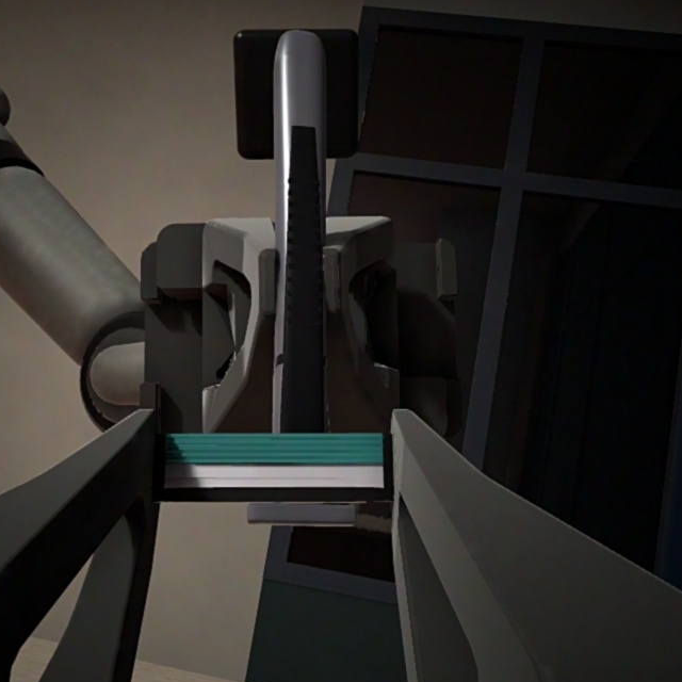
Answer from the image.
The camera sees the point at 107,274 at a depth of 40.1 centimeters.
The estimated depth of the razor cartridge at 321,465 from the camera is 12.8 centimeters.
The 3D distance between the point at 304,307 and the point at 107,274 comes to 26.7 centimeters.
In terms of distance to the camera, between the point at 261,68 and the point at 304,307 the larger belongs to the point at 261,68.
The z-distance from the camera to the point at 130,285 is 40.4 centimeters.
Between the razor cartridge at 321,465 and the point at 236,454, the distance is 1.4 centimeters.
